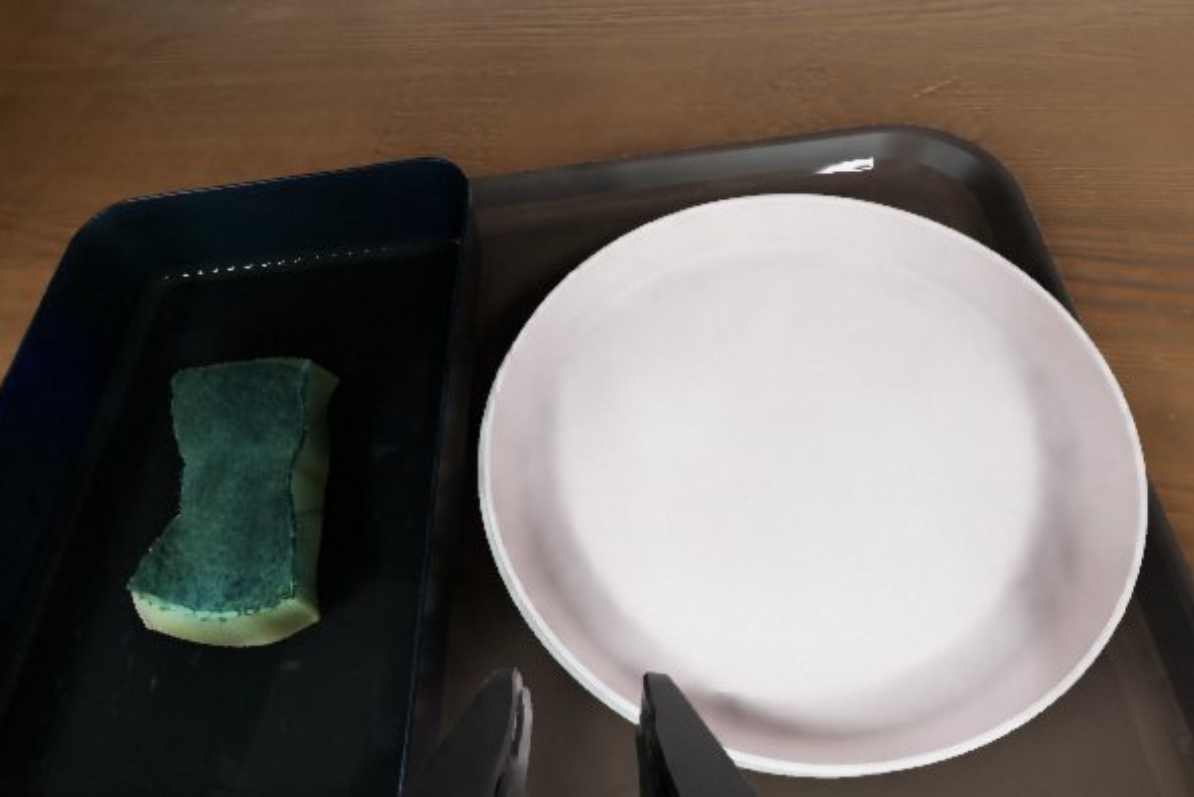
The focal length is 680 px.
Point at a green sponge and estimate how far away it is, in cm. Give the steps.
Pixel: (236, 481)
Opposite edges: (220, 645), (242, 361)
Apparent size = √((242 − 220)² + (645 − 361)²) = 285 px
Actual size ≈ 10.3 cm
Distance from the camera = focal length × actual size / apparent size = 680 × 10.3 / 285 = 24.6 cm
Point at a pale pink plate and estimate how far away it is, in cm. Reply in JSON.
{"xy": [963, 519], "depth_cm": 19.9}
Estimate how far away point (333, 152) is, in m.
0.372
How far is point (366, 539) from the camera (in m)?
0.250
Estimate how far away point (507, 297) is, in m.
0.296
